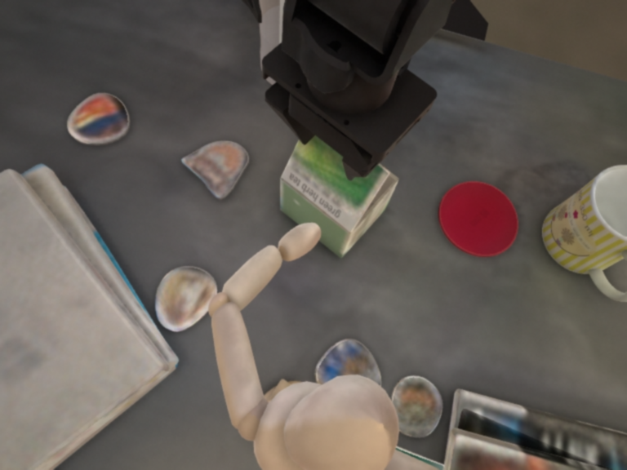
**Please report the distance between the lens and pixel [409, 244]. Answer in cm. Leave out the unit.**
54.0

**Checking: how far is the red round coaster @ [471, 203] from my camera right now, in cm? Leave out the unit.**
55.8

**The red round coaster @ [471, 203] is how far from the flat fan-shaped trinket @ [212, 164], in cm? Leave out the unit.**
28.5

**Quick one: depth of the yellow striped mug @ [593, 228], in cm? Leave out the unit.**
47.1

